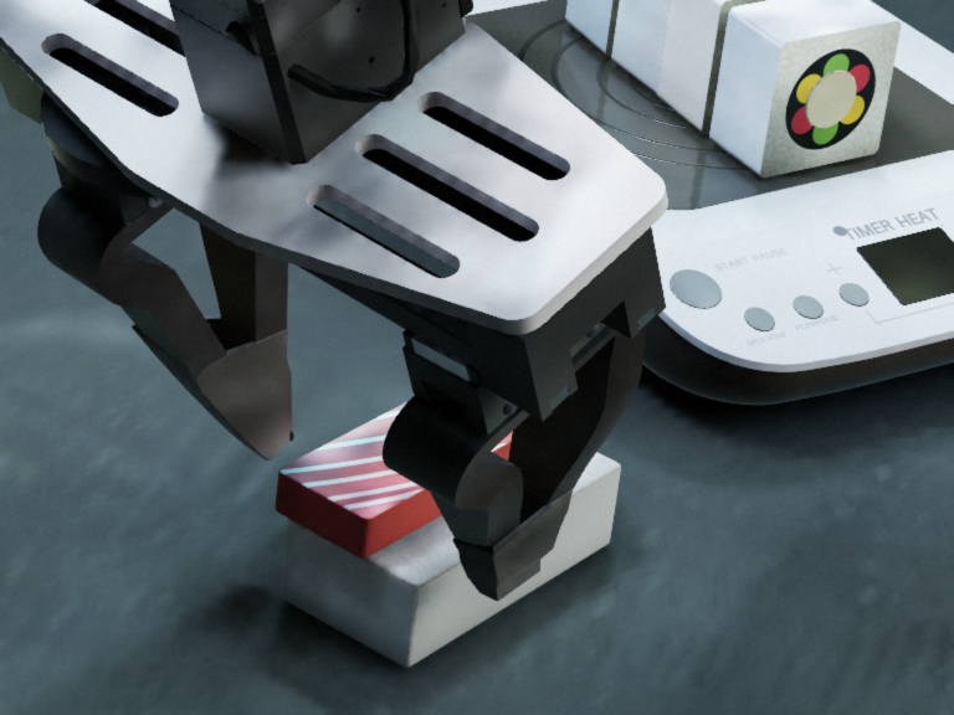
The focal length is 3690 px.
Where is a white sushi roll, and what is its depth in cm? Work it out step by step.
Pixel: (793, 61)
Endpoints: (719, 73), (887, 100)
Apparent span = √((887 − 719)² + (100 − 73)²) = 170 px
Physical span ≈ 4.4 cm
Distance from the camera = focal length × physical span / apparent span = 3690 × 4.4 / 170 = 95.5 cm
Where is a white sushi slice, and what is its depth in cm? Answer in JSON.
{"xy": [642, 63], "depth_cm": 95.0}
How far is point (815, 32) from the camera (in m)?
0.903
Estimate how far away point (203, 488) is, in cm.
83.2
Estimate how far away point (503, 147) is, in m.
0.694
